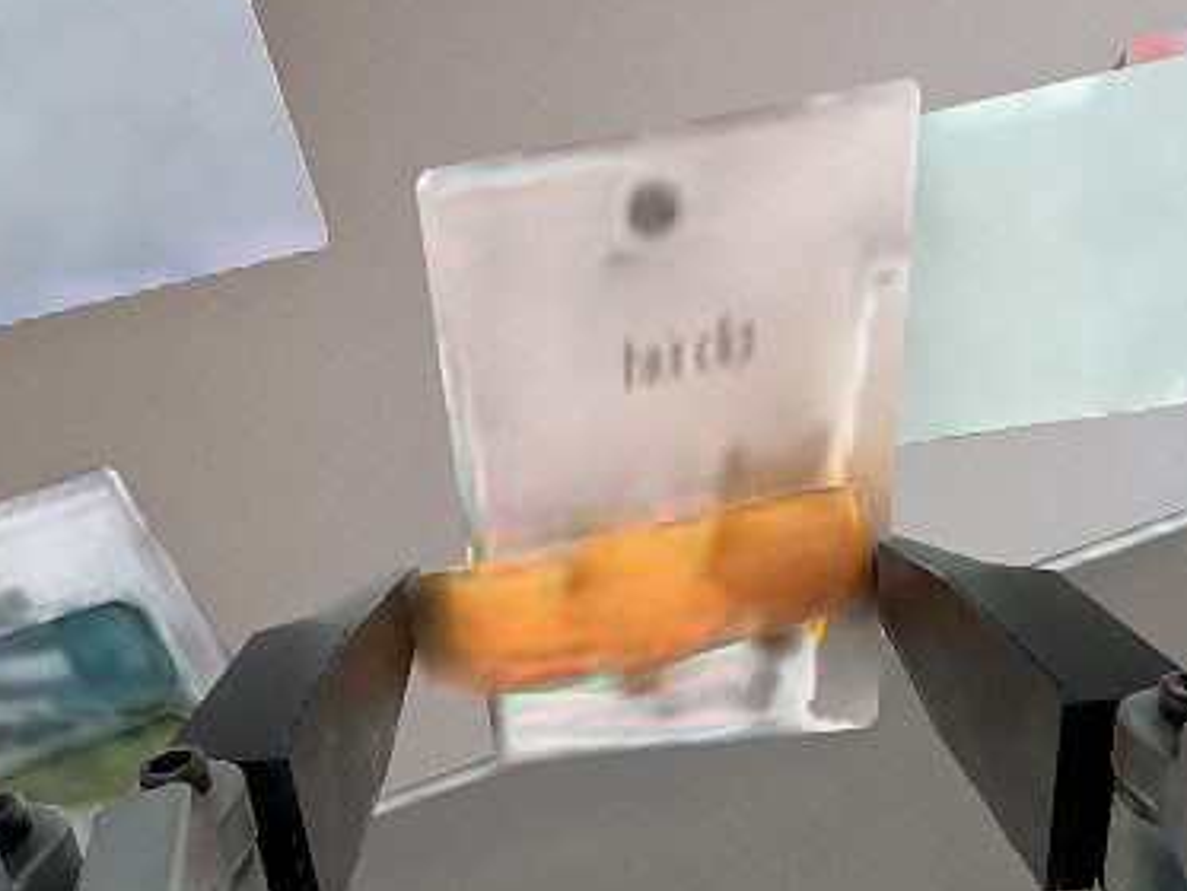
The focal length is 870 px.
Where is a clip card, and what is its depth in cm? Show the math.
Location: (628, 453)
Endpoints: (655, 747), (670, 124)
Size in the image = √((670 − 655)² + (747 − 124)²) = 623 px
Real size ≈ 8.8 cm
Distance = focal length × real size ÷ size in the image = 870 × 8.8 ÷ 623 = 12.3 cm
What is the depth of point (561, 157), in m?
0.105
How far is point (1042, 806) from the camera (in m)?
0.080
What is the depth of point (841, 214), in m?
0.106
